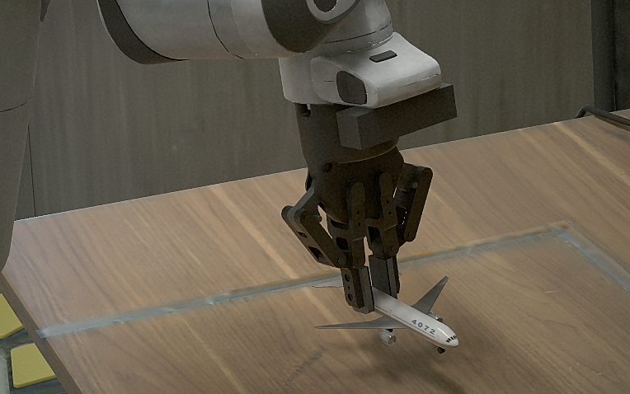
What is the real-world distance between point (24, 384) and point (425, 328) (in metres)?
1.26

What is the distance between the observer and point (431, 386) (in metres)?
1.91

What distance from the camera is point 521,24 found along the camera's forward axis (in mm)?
3751

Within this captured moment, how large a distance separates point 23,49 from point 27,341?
7.099ft

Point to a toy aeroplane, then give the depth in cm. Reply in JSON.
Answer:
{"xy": [423, 317], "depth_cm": 188.7}

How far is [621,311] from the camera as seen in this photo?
79.14 inches

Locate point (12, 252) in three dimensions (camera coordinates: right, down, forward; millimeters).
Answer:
(-257, 47, 2135)

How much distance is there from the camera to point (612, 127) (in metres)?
2.35

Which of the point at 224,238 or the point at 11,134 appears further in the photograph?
the point at 224,238

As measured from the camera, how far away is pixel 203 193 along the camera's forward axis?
2.24 m

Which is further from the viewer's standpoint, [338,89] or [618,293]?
[618,293]

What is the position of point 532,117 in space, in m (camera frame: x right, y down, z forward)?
(0.330, -0.121, 3.822)

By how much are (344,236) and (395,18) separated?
1784 millimetres

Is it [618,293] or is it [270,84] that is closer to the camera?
[618,293]

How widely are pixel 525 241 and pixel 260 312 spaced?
0.833 ft

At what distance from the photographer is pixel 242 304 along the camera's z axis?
2037 mm

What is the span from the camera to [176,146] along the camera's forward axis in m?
3.61

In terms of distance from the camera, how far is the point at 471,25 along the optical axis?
3.72 m
